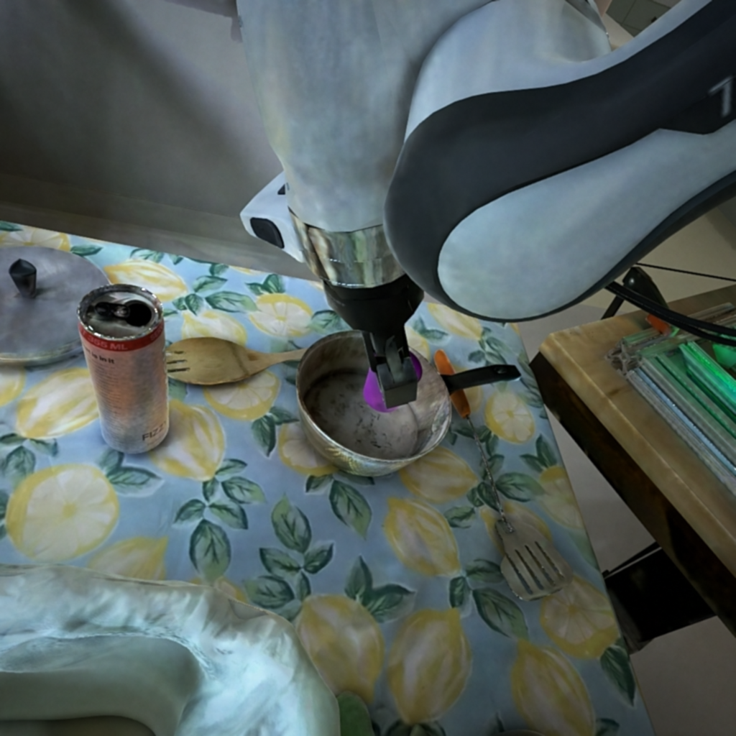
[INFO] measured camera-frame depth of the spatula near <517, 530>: 19.9 inches
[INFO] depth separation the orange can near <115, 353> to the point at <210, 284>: 10.5 inches
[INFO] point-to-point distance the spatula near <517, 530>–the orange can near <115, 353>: 15.6 inches
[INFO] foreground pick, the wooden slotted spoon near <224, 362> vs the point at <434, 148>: The point at <434, 148>
